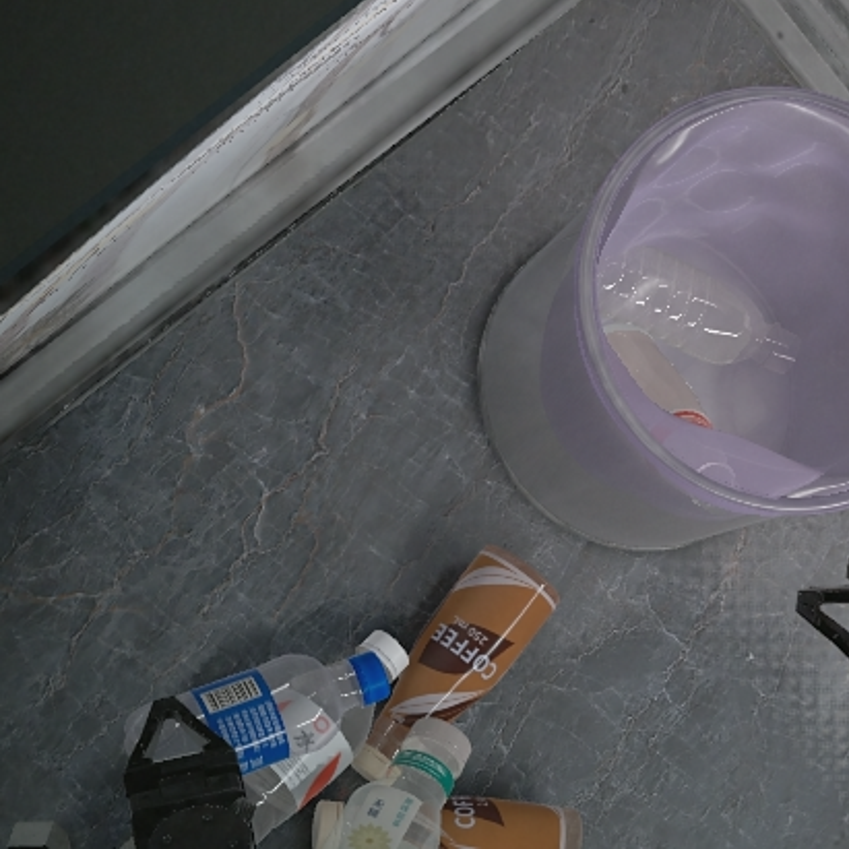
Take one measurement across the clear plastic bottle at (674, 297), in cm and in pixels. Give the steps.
Physical size ≈ 5.2 cm
Opposite edges: (657, 338), (690, 264)
Size in pixels = √((690 − 657)² + (338 − 264)²) = 81 px
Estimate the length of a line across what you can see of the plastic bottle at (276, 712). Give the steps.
Physical size ≈ 5.9 cm
Opposite edges: (258, 665), (293, 757)
Size in pixels = √((293 − 258)² + (757 − 665)²) = 98 px
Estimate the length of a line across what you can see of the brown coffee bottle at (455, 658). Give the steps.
Physical size ≈ 14.7 cm
Opposite edges: (383, 753), (528, 566)
Size in pixels = √((528 − 383)² + (753 − 566)²) = 237 px
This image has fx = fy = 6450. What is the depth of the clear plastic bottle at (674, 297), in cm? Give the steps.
Distance from the camera = focal length × physical size / size in pixels = 6450 × 5.2 / 81 = 414.1 cm
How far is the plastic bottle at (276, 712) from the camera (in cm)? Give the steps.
Distance from the camera = focal length × physical size / size in pixels = 6450 × 5.9 / 98 = 388.3 cm
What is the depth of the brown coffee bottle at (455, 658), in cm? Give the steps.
Distance from the camera = focal length × physical size / size in pixels = 6450 × 14.7 / 237 = 400.1 cm
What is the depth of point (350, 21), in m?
3.149
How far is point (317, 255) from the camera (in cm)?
409.2
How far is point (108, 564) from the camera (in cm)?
400.5
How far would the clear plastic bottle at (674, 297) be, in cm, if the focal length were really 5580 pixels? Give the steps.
Distance from the camera = focal length × physical size / size in pixels = 5580 × 5.2 / 81 = 358.2 cm
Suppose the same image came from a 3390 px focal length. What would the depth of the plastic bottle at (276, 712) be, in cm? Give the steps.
Distance from the camera = focal length × physical size / size in pixels = 3390 × 5.9 / 98 = 204.1 cm
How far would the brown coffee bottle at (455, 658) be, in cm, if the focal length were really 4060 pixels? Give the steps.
Distance from the camera = focal length × physical size / size in pixels = 4060 × 14.7 / 237 = 251.8 cm
